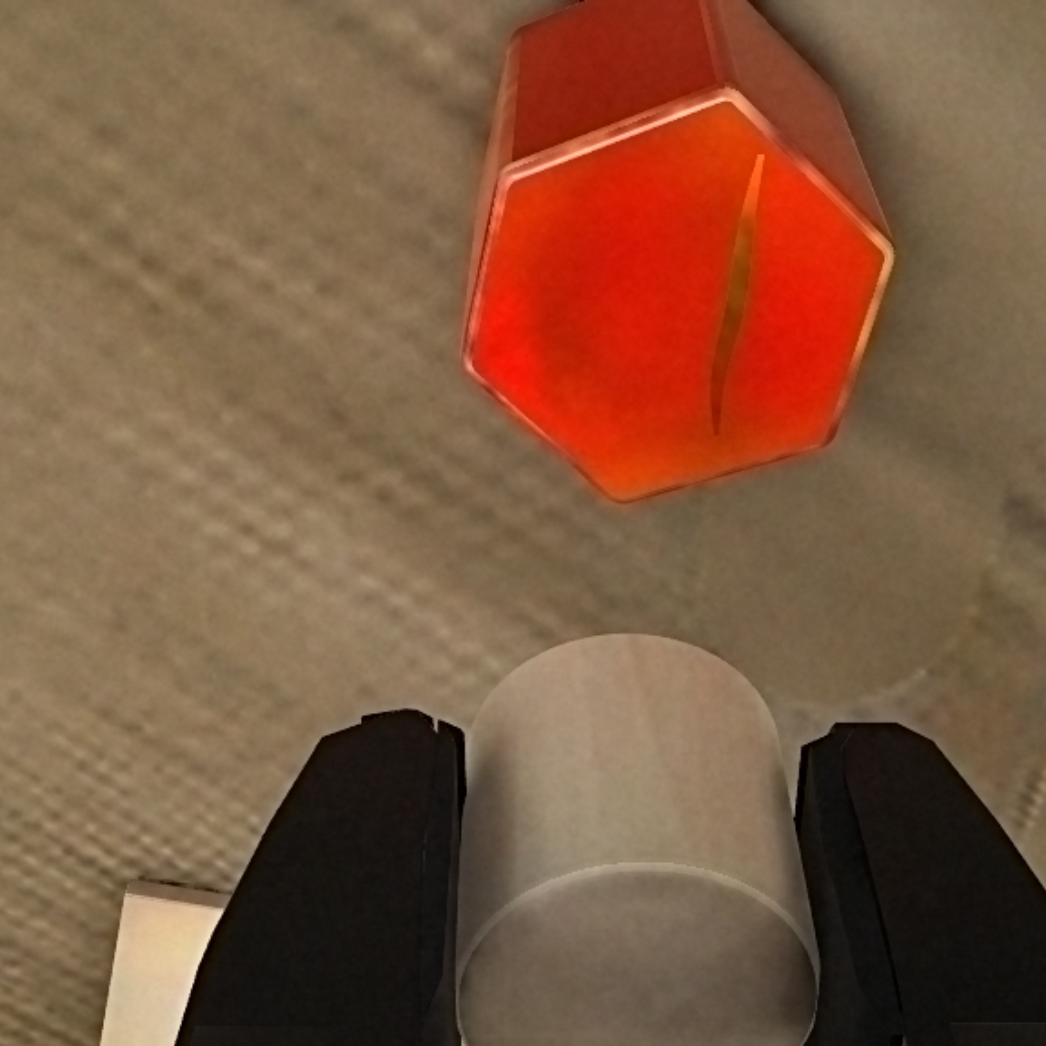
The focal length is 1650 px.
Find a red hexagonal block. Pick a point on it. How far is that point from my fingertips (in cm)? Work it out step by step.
Where the fingertips would meet: at (625, 815), depth ≈ 14.8 cm
Red hexagonal block: at (649, 217), depth ≈ 14.5 cm
Forward = object depth − fingertip depth = 14.5 − 14.8 = -0.3 cm
Right of the fingertips ≈ 0.2 cm
Down from the fingertips ≈ -5.3 cm
Total distance = √(forward² + right² + down²) = √((-0.3)² + 0.2² + (-5.3)²) = 5.3 cm
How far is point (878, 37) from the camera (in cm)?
17.9
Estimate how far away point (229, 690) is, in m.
0.231
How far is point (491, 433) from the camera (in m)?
0.207
